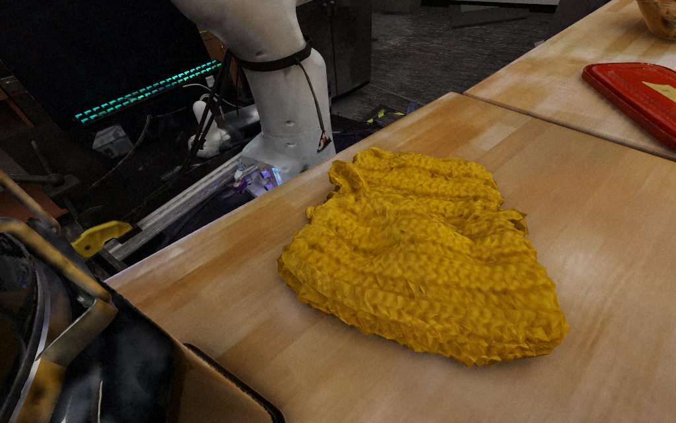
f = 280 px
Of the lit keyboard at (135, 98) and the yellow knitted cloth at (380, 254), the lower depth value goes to the yellow knitted cloth.
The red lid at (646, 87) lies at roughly 37.9 cm from the camera.
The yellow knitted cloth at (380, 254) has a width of 17.0 cm.
